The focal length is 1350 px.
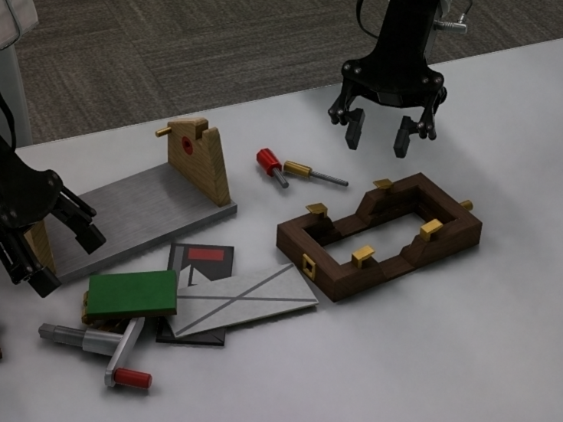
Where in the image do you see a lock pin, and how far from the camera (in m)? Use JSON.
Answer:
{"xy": [273, 168], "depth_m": 1.267}

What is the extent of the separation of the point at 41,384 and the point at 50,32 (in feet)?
6.625

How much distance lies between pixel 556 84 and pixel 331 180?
0.315m

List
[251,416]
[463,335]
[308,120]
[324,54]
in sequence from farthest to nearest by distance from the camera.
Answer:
[324,54] > [308,120] > [463,335] > [251,416]

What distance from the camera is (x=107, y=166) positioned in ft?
4.195

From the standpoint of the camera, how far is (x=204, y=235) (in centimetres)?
120.1

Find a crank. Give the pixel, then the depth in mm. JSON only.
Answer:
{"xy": [109, 345], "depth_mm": 1060}

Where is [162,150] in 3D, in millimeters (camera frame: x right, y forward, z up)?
(-115, 1304, 58)

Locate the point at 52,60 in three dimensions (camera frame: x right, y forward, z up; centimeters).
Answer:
(-48.7, 287.3, 32.1)

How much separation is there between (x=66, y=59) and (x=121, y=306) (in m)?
1.871

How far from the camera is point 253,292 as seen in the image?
44.49 inches

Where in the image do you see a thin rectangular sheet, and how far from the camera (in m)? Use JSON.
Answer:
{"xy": [218, 306], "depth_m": 1.114}

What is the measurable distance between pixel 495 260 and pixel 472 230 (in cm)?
3.2

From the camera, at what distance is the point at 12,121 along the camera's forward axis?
1022mm

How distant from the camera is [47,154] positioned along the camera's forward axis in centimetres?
129.0

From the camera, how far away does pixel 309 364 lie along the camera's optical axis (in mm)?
1074

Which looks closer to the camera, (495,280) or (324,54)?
(495,280)

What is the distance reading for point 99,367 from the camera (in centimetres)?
106.1

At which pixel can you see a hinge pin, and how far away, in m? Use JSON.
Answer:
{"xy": [306, 170], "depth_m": 1.271}

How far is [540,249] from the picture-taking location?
120.5 cm

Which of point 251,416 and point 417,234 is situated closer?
point 251,416

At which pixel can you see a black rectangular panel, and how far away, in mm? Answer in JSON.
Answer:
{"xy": [211, 262], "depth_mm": 1164}
